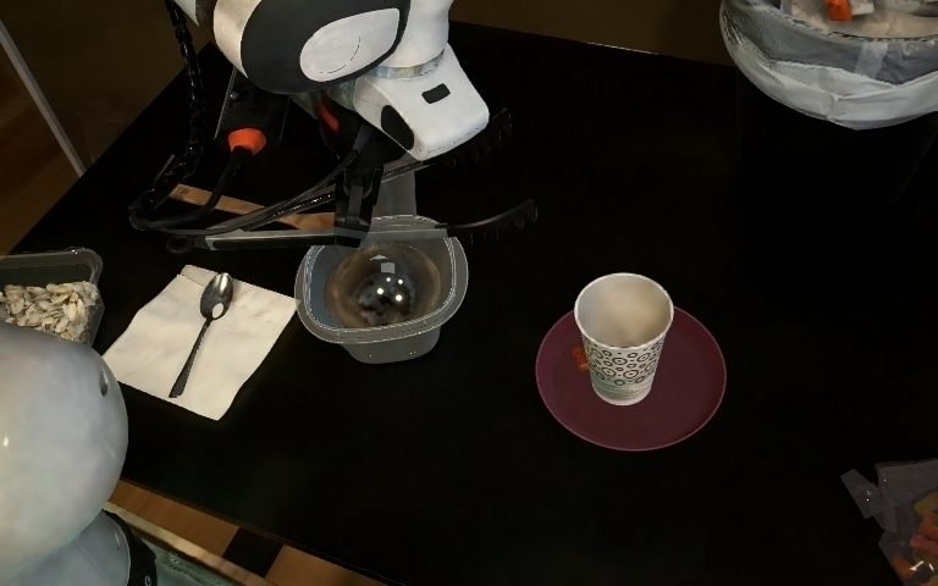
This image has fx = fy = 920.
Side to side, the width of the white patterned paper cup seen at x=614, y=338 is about 8cm.
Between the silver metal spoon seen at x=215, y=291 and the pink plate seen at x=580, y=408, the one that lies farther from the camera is the silver metal spoon.
